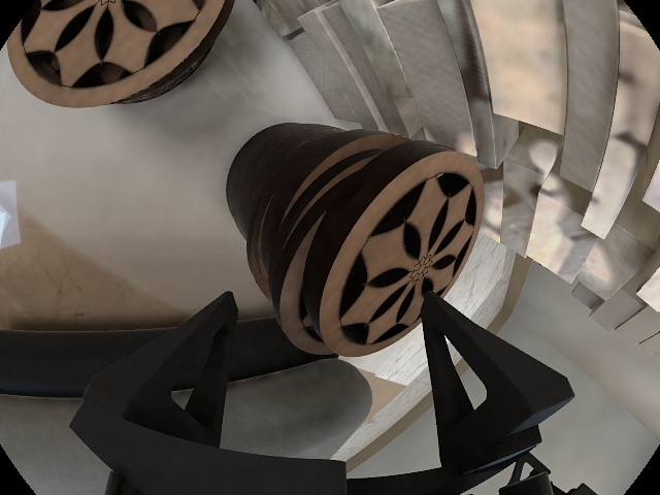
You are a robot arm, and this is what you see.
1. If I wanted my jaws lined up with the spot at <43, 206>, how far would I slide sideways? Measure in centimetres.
Left by 25.5 cm.
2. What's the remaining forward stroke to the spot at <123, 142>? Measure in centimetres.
10.0 cm.
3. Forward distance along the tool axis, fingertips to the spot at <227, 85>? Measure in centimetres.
15.3 cm.
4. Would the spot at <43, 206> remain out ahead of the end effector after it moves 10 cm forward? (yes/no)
No.
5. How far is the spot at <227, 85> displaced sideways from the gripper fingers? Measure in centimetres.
Left by 9.0 cm.
